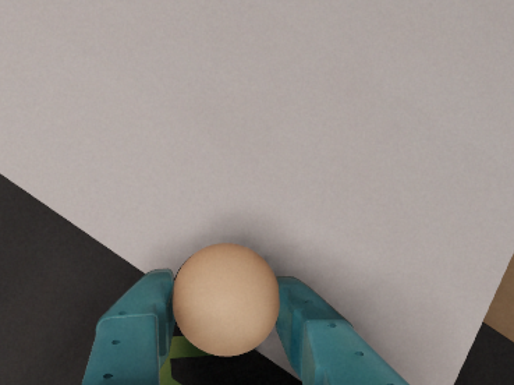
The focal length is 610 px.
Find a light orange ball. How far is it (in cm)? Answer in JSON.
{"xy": [222, 321], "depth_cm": 13.1}
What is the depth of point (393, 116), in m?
0.222
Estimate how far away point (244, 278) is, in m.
0.134
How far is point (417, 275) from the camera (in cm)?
20.7
